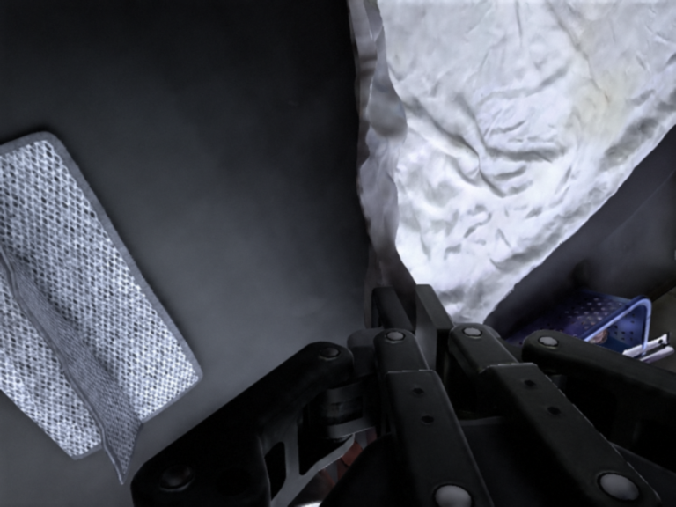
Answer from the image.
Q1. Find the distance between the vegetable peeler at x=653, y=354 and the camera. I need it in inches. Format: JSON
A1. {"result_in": 18.9}

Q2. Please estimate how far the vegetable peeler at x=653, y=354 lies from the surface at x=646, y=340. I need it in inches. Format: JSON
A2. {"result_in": 0.9}

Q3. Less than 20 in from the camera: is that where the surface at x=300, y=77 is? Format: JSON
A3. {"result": true}

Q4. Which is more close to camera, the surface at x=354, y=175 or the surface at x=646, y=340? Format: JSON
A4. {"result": "surface at x=354, y=175"}

